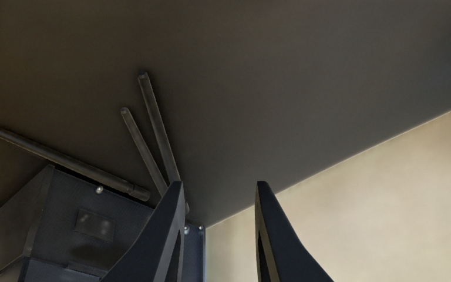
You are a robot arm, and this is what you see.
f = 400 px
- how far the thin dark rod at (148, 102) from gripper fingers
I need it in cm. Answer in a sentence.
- The fingertips are 20.9cm from the thin dark rod at (148, 102).
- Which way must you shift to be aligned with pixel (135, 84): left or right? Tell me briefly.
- Left, judging by the image.
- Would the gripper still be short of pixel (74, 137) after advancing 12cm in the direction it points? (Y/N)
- Y
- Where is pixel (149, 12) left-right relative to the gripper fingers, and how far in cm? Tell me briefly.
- From here, 5.0cm left.
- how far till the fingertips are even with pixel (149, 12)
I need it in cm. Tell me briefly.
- Still 17.4cm.
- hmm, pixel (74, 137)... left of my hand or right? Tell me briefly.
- Left, no doubt.
